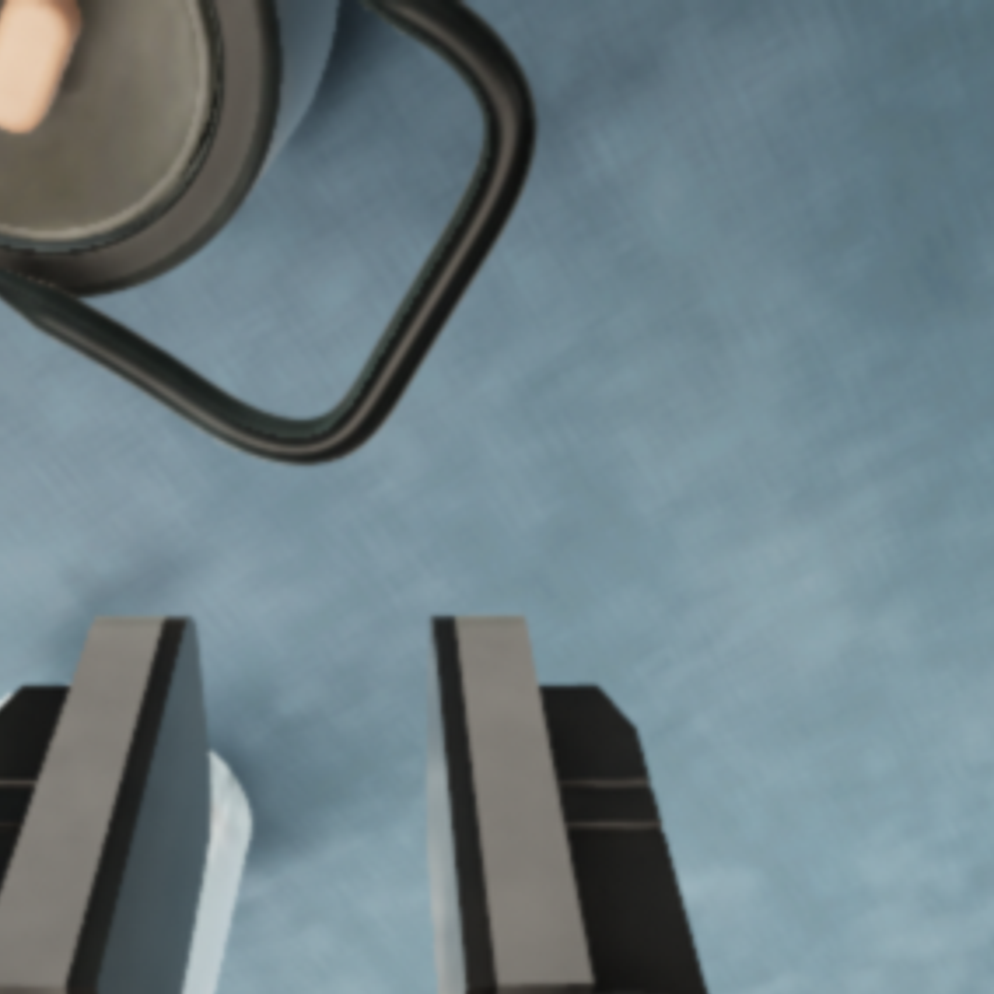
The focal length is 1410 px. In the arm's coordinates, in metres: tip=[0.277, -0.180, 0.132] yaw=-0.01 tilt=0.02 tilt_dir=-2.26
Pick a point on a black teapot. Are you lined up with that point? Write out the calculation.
Black teapot: at (57, 278)
Spot straight below the gripper: (369, 42)
Gap right in the picture ~ -0.051 m
Gap up in the picture ~ -0.022 m
Picture right, in the arm's axes = (cos(yaw), sin(yaw)) = (cos(-0.01), sin(-0.01)) = (1.000, -0.010)
Picture up, in the arm's axes = (-sin(yaw), cos(yaw)) = (0.010, 1.000)
Move = gap right * picture right + gap up * picture up = -0.051 * (1.000, -0.010) + (-0.022) * (0.010, 1.000) = (-0.051, -0.021) m
New position = tip + move = (0.277, -0.180) + (-0.051, -0.021) = (0.226, -0.201) m
Length of the move = sqrt((-0.051)**2 + (-0.021)**2) = 0.055 m
Lined up (within 0.02 m)? 0.055 >= 0.02, so no
